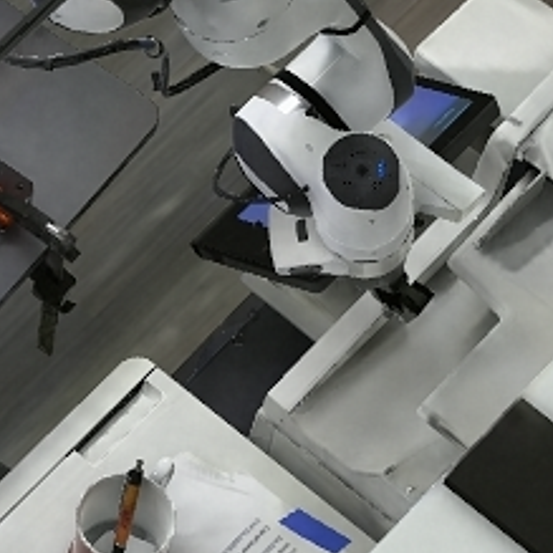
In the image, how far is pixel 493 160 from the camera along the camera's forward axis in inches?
172.97

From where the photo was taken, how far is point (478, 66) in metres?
4.568

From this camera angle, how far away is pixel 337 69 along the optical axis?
4084 millimetres

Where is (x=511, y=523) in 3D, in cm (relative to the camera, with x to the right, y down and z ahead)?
(17.4, 18.3, 341.2)

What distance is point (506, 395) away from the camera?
13.919ft

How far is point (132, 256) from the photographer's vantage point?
5.565 m

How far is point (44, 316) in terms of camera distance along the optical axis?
4.456 m

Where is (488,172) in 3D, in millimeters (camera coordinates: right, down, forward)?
(203, -99, 4409)

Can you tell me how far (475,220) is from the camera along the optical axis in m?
4.423

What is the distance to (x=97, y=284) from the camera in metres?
5.539

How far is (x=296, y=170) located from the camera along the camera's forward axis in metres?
4.057
